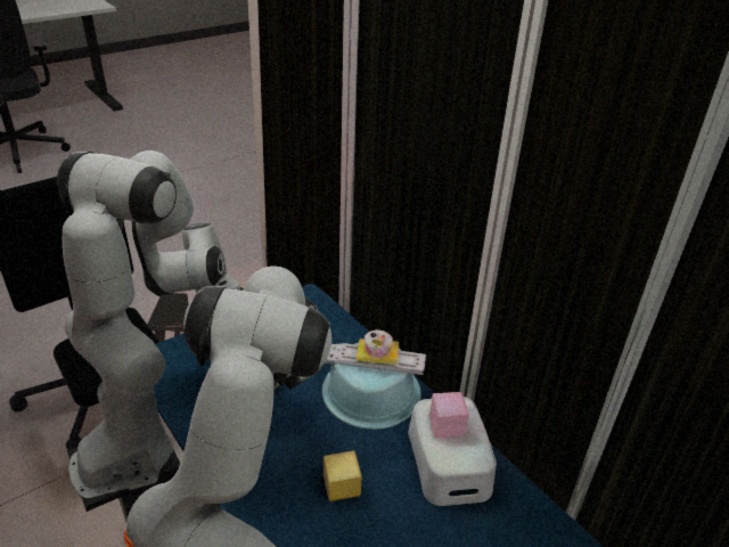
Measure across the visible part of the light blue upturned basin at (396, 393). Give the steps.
Physical span ≈ 14.4 cm
Edge pixels: (367, 428), (374, 369)
Span in pixels = sqrt((374 - 367)^2 + (428 - 369)^2) = 59 px
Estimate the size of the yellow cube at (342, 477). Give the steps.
Physical span ≈ 9.5 cm
Edge pixels: (338, 453), (346, 497)
Span in pixels = sqrt((346 - 338)^2 + (497 - 453)^2) = 45 px
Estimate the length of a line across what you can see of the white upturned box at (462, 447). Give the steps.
Physical span ≈ 17.2 cm
Edge pixels: (415, 460), (489, 441)
Span in pixels = sqrt((489 - 415)^2 + (460 - 441)^2) = 76 px
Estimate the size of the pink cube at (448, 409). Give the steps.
Physical span ≈ 9.4 cm
Edge pixels: (447, 393), (450, 436)
Span in pixels = sqrt((450 - 447)^2 + (436 - 393)^2) = 43 px
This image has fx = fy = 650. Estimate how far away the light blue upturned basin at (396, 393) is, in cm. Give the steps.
Distance from the camera = focal length * physical span / span in pixels = 650 * 14.4 / 59 = 158.6 cm
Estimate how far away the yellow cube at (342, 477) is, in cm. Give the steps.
Distance from the camera = focal length * physical span / span in pixels = 650 * 9.5 / 45 = 137.2 cm
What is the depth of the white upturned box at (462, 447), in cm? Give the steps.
Distance from the camera = focal length * physical span / span in pixels = 650 * 17.2 / 76 = 147.1 cm
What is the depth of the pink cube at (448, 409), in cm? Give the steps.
Distance from the camera = focal length * physical span / span in pixels = 650 * 9.4 / 43 = 142.1 cm
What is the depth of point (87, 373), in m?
2.059
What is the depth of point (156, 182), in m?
1.140
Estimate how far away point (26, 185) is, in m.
1.962
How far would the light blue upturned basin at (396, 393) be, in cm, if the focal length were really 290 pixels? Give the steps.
Distance from the camera = focal length * physical span / span in pixels = 290 * 14.4 / 59 = 70.8 cm
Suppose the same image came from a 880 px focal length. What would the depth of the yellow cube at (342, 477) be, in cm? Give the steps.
Distance from the camera = focal length * physical span / span in pixels = 880 * 9.5 / 45 = 185.8 cm
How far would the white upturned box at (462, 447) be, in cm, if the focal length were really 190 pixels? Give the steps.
Distance from the camera = focal length * physical span / span in pixels = 190 * 17.2 / 76 = 43.0 cm
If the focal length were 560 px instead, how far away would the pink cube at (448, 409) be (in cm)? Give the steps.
Distance from the camera = focal length * physical span / span in pixels = 560 * 9.4 / 43 = 122.4 cm
